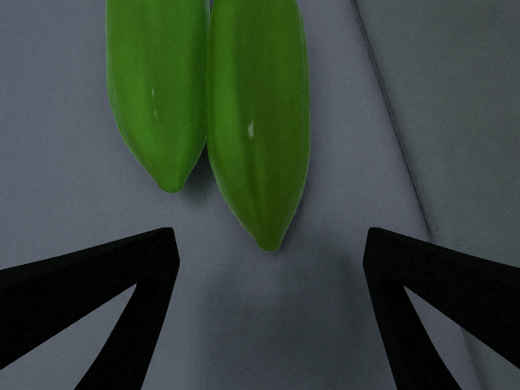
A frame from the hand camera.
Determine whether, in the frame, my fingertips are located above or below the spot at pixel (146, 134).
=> In the frame, the fingertips are below the spot at pixel (146, 134).
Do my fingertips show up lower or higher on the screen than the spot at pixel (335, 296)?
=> In the shot, the fingertips appear higher than the spot at pixel (335, 296).
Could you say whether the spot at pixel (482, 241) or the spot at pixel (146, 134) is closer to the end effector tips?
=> Should be the spot at pixel (146, 134).
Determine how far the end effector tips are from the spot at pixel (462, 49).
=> Close to 4.4 in.
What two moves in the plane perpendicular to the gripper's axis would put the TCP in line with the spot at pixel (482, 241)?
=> Aligning the claw with the spot at pixel (482, 241) in the end effector's frame takes 3.9 in to the right and 0.9 in down.
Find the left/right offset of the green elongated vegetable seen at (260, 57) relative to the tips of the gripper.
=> 0.2 in to the left or so.
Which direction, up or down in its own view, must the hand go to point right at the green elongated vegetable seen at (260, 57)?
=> It has to go up to point at the green elongated vegetable seen at (260, 57).
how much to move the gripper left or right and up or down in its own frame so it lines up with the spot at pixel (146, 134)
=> The in-plane displacement from the gripper axis to the spot at pixel (146, 134) amounts to 2.1 in to the left and 1.0 in up.
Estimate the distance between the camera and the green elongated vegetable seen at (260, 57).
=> Around 4.3 in.
